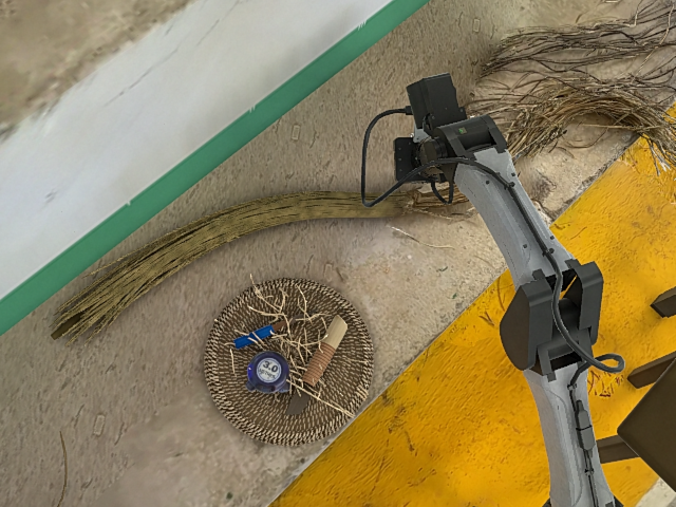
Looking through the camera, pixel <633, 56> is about 122.2 centimeters away.
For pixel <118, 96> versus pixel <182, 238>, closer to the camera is pixel <118, 96>.
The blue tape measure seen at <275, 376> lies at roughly 94.7 centimeters from the camera.
